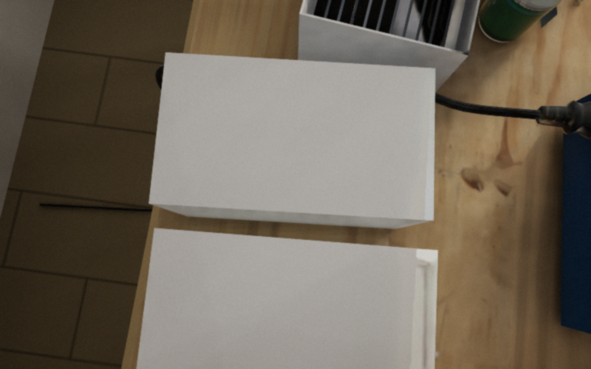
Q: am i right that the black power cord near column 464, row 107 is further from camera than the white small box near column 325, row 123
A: yes
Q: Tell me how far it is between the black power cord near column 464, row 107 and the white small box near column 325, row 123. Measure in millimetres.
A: 112
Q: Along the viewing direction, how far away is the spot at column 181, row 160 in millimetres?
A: 256
